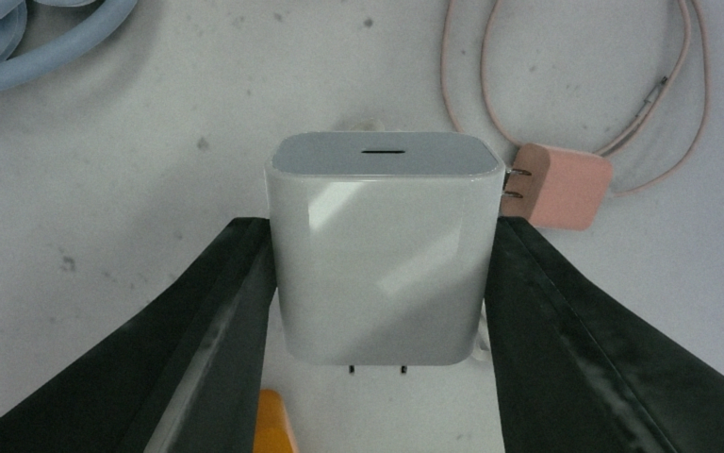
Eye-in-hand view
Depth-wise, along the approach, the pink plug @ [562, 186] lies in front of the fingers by 0.121m.
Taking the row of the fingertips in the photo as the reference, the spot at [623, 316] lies below it.
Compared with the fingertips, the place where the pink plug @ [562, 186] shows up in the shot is higher.
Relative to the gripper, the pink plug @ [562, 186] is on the right.
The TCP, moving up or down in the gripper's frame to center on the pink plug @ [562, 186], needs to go 0.032m down.
